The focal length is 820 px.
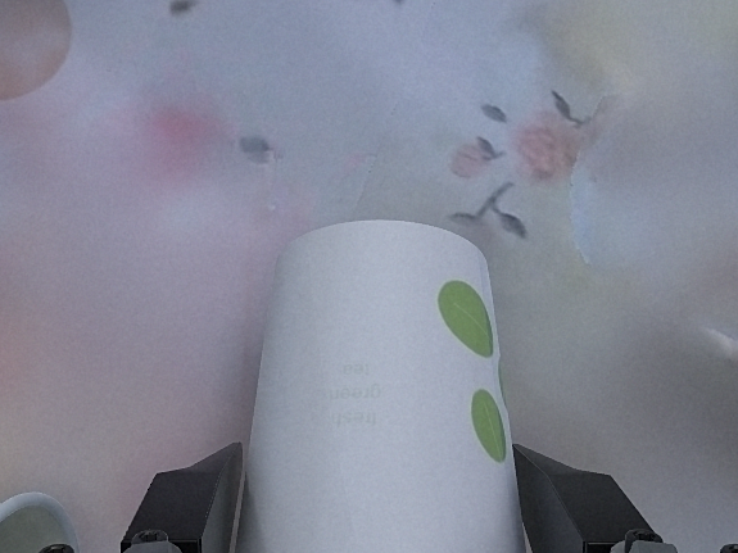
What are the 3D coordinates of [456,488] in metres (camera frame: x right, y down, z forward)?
(0.016, 0.038, 0.147)

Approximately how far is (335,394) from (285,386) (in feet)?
0.043

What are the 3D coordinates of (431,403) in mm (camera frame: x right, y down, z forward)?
(12, 24, 154)

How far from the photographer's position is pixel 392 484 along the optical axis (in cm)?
14.4

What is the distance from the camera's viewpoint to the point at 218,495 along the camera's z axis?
0.146 m

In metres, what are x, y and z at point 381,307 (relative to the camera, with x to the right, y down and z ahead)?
(0.002, 0.006, 0.163)

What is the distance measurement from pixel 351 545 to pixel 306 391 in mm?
32

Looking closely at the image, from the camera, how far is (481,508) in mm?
149

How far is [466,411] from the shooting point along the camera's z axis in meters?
0.157

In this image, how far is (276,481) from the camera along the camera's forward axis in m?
0.153

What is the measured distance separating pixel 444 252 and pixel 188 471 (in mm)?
69

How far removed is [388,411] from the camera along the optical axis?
0.498 ft

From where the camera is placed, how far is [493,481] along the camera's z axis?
0.155 metres

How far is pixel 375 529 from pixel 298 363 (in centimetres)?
3.8

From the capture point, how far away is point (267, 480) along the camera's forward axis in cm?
15.5

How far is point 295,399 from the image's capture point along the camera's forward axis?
15.9cm
